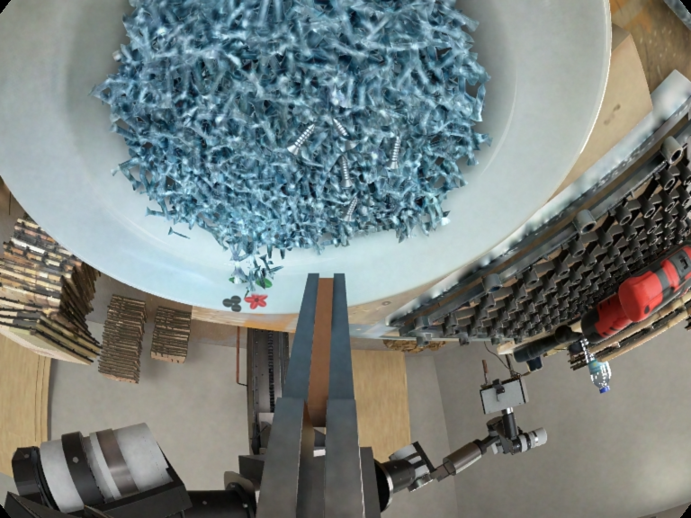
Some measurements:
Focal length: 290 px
Input: Is distance camera to the surface at (126, 243) smaller than 50 millimetres?
[A] Yes
[B] No
Output: B
Input: What distance separates the surface at (600, 328) from the camera?
[A] 174 millimetres
[B] 266 millimetres
Output: B
Input: What is the distance between the camera and the surface at (328, 96)?
[A] 44 millimetres
[B] 81 millimetres
[C] 24 millimetres
[D] 13 millimetres
Output: B
Input: In terms of distance to the camera, which is greater: the surface at (328, 335) or the surface at (349, 268)?
[A] the surface at (328, 335)
[B] the surface at (349, 268)
Output: B
Input: distance from the surface at (600, 328) to the surface at (126, 456)?
[A] 239 millimetres
[B] 523 millimetres
Output: B
Input: Assess if the surface at (126, 456) is at a larger distance from the camera than the surface at (551, 126).
[A] No
[B] Yes
Output: B
Input: How far apart are the surface at (349, 268) and the surface at (328, 96) in real space, point to point?
[A] 10 millimetres
[B] 42 millimetres
[C] 20 millimetres
[D] 87 millimetres
Output: D
